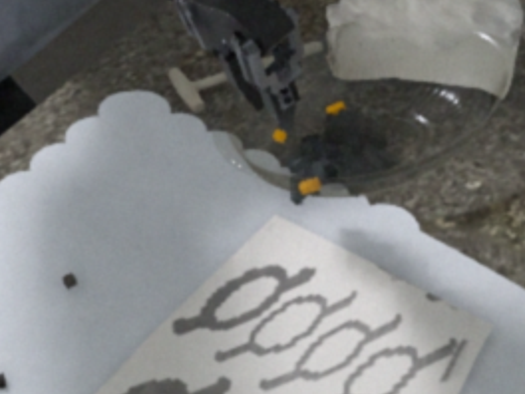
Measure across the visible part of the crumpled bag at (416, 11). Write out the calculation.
Actual span: about 15.9 cm
Opposite edges: (326, 10), (522, 14)
Span in the image = sqrt((522 - 326)^2 + (14 - 10)^2) = 196 px
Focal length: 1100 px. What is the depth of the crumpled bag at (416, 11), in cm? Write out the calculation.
Distance from the camera = focal length * actual span / span in the image = 1100 * 15.9 / 196 = 89.2 cm
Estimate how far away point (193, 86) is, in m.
0.91
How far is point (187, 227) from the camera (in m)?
0.80
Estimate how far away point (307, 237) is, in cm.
78.1
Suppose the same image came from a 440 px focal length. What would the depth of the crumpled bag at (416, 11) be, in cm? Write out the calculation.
Distance from the camera = focal length * actual span / span in the image = 440 * 15.9 / 196 = 35.7 cm
